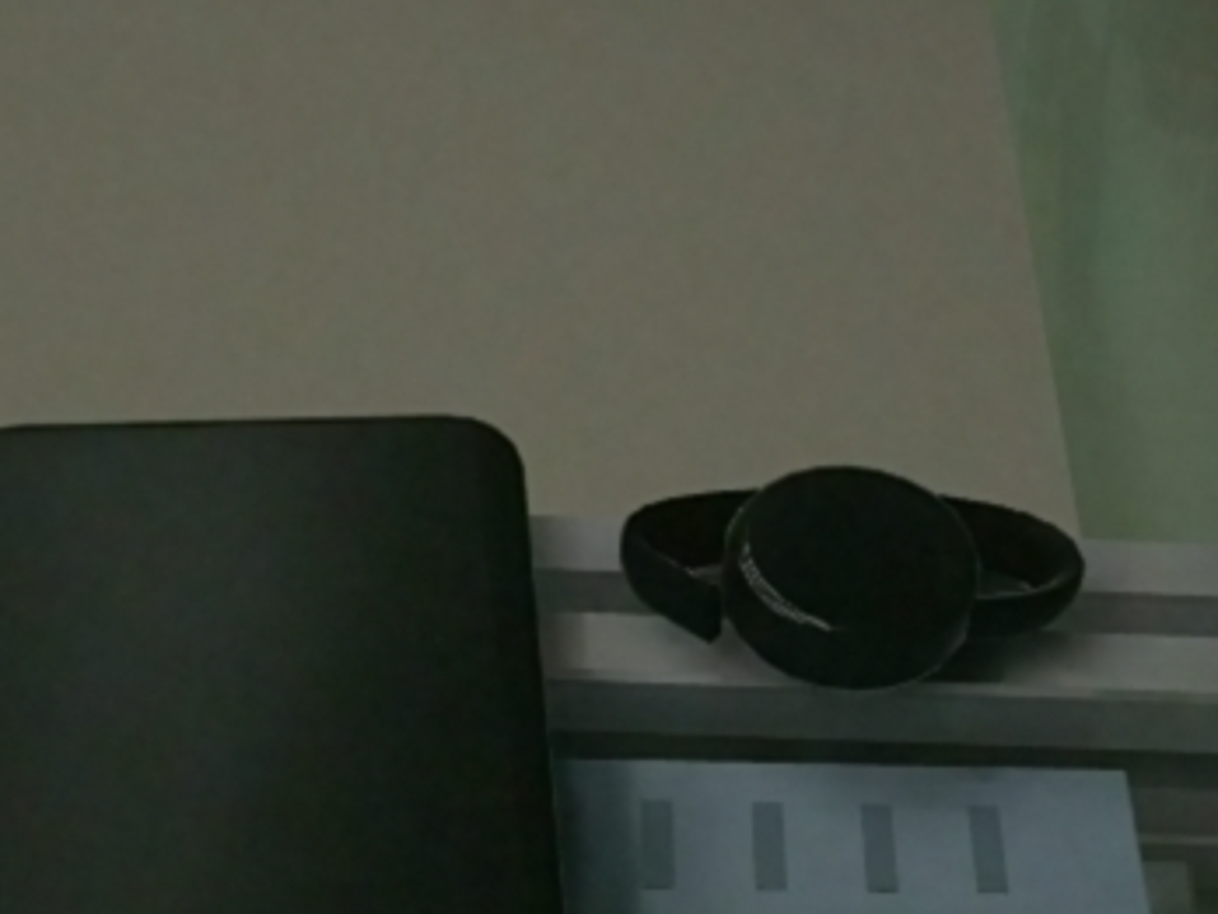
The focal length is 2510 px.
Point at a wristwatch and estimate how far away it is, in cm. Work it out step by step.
Position in the image: (817, 558)
Endpoints: (631, 514), (1031, 632)
Size in pixels = √((1031 - 631)² + (632 - 514)²) = 417 px
True size ≈ 5.5 cm
Depth = focal length · true size / size in pixels = 2510 · 5.5 / 417 = 33.1 cm
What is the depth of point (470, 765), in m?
0.29
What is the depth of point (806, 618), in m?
0.32
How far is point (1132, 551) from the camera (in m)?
0.35
